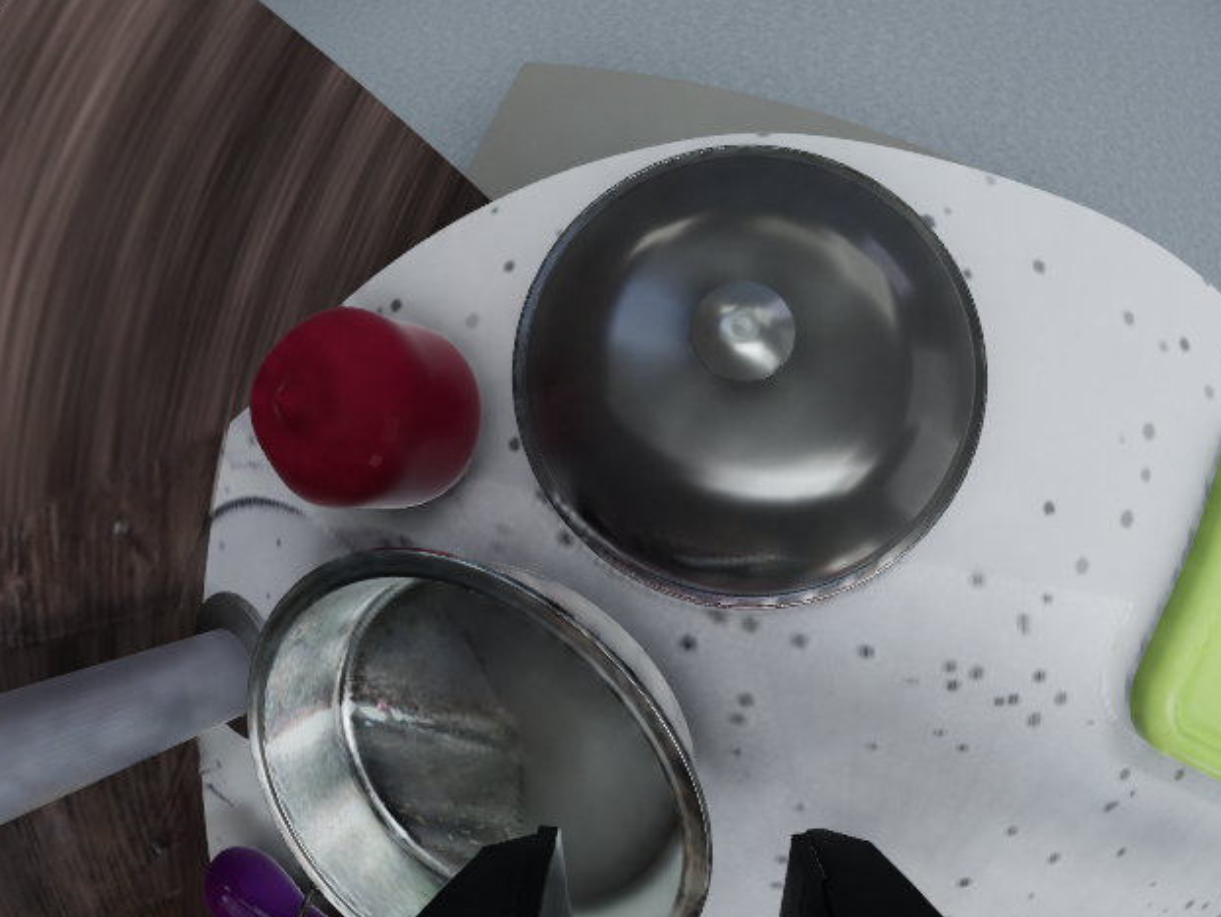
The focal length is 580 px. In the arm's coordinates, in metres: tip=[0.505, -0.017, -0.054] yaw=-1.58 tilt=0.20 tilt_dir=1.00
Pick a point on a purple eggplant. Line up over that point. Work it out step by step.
Purple eggplant: pixel (232, 876)
Where the gripper would land: (684, 849)
Error right in the image ≈ -0.134 m
Error up in the image ≈ -0.052 m
Image right, in the arm's axes = (cos(yaw), sin(yaw)) = (cos(-1.58), sin(-1.58)) = (-0.009, -1.000)
Image up, in the arm's axes = (-sin(yaw), cos(yaw)) = (1.000, -0.009)
Move = error right · image right + error up · image up = -0.134 · (-0.009, -1.000) + (-0.052) · (1.000, -0.009) = (-0.051, 0.134) m
New position = tip + move = (0.505, -0.017) + (-0.051, 0.134) = (0.454, 0.117) m
Distance to move = √((-0.051)² + 0.134²) = 0.143 m
Lined up already (within 0.02 m)? 0.143 ≥ 0.02, so no
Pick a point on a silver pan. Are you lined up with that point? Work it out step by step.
Silver pan: pixel (532, 692)
Where the gripper would land: (684, 849)
Error right in the image ≈ -0.035 m
Error up in the image ≈ 0.019 m
Image right, in the arm's axes = (cos(yaw), sin(yaw)) = (cos(-1.58), sin(-1.58)) = (-0.009, -1.000)
Image up, in the arm's axes = (-sin(yaw), cos(yaw)) = (1.000, -0.009)
Move = error right · image right + error up · image up = -0.035 · (-0.009, -1.000) + 0.019 · (1.000, -0.009) = (0.019, 0.035) m
New position = tip + move = (0.505, -0.017) + (0.019, 0.035) = (0.524, 0.018) m
Distance to move = √(0.019² + 0.035²) = 0.040 m
Lined up (within 0.02 m)? 0.040 ≥ 0.02, so no
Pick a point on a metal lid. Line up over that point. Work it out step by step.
Metal lid: pixel (825, 364)
Where the gripper would land: (684, 849)
Error right in the image ≈ 0.021 m
Error up in the image ≈ 0.082 m
Image right, in the arm's axes = (cos(yaw), sin(yaw)) = (cos(-1.58), sin(-1.58)) = (-0.009, -1.000)
Image up, in the arm's axes = (-sin(yaw), cos(yaw)) = (1.000, -0.009)
Move = error right · image right + error up · image up = 0.021 · (-0.009, -1.000) + 0.082 · (1.000, -0.009) = (0.082, -0.022) m
New position = tip + move = (0.505, -0.017) + (0.082, -0.022) = (0.587, -0.039) m
Distance to move = √(0.082² + (-0.022)²) = 0.085 m
Lined up already (within 0.02 m)? 0.085 ≥ 0.02, so no
